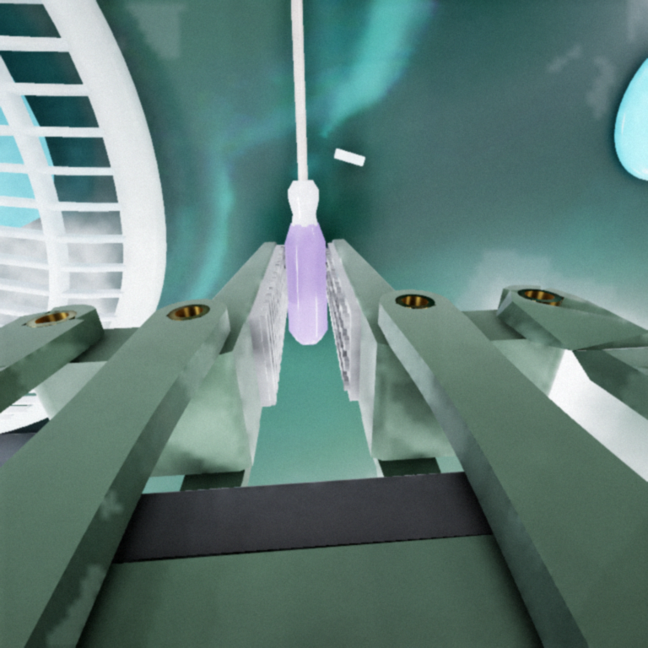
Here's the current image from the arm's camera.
[INFO] the purple handled screwdriver @ (307, 302) vs point (472, 576) farther: the purple handled screwdriver @ (307, 302)
[INFO] point (102, 416) vs point (59, 93) farther: point (59, 93)
[INFO] the white fan @ (140, 255) vs point (95, 402) farther: the white fan @ (140, 255)
